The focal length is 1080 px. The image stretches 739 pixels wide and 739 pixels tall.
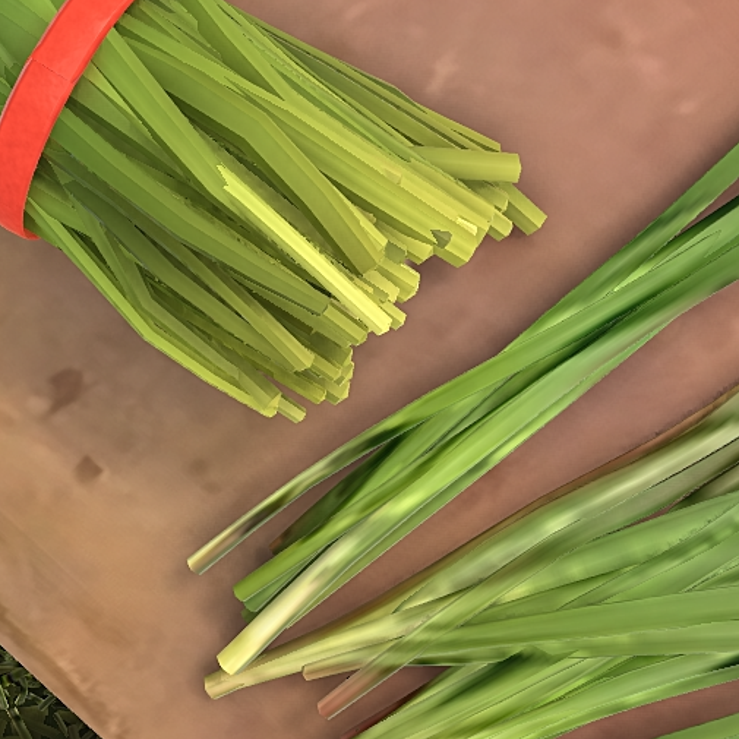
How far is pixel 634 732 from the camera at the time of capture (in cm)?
31.6

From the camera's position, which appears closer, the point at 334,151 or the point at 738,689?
the point at 334,151

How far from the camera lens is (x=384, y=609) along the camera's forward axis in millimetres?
302

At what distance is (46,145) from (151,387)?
0.292 ft

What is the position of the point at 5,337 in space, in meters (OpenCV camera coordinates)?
(-0.100, -0.009, 0.295)

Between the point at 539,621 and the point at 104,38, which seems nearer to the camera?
the point at 104,38

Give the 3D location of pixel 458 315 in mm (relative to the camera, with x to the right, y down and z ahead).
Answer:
(24, -15, 295)

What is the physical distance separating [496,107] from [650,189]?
0.154ft

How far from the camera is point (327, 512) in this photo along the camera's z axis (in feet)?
0.958

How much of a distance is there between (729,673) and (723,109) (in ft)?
0.507

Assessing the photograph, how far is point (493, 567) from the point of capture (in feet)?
0.981

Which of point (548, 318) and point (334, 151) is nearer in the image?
point (334, 151)

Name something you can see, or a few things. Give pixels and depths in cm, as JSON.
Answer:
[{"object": "green onion", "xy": [479, 403], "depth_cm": 28.3}]

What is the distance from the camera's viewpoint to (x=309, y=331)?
246 millimetres

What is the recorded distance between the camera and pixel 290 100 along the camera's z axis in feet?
0.772

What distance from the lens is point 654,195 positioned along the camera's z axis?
0.950 feet

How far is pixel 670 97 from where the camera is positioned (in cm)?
28.5
